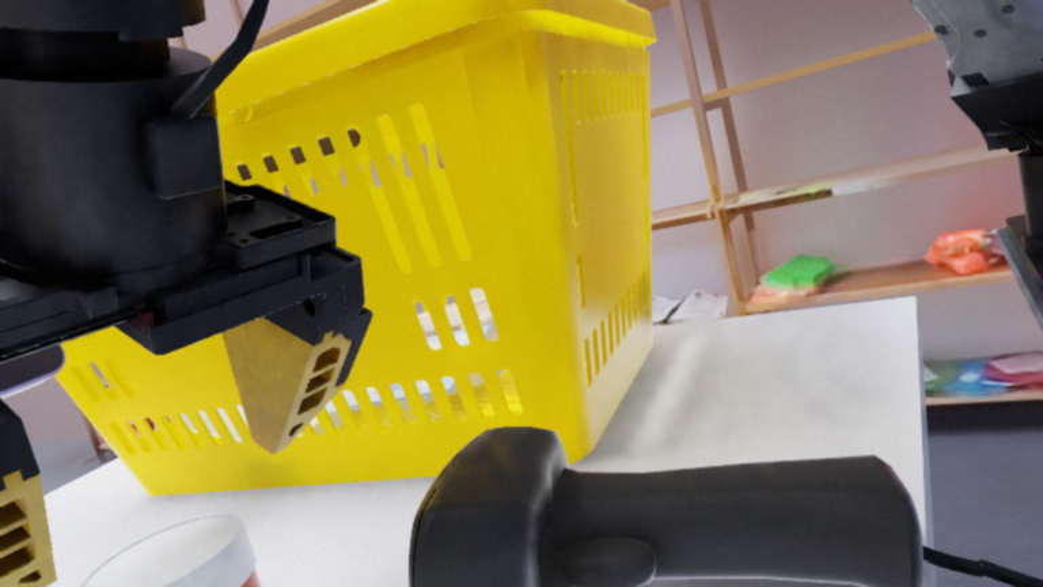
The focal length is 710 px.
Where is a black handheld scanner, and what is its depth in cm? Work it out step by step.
Pixel: (497, 523)
Opposite edges: (419, 506), (915, 506)
Size in the image = 915 − 419 = 496 px
True size ≈ 13.9 cm
Distance from the camera = focal length × true size ÷ size in the image = 710 × 13.9 ÷ 496 = 19.9 cm
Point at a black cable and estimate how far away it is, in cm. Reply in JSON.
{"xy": [936, 557], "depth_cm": 21.9}
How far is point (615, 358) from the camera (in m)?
0.414
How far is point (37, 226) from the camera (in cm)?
16.4
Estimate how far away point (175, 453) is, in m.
0.454
